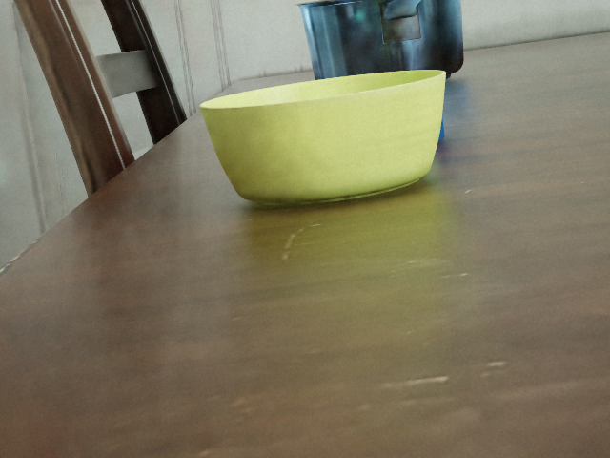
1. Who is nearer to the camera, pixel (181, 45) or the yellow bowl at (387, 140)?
the yellow bowl at (387, 140)
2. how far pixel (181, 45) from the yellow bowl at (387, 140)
approx. 104.1cm
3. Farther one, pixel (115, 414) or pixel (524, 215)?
pixel (524, 215)
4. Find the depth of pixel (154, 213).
approx. 66.3cm
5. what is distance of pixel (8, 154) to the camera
approx. 164.7cm
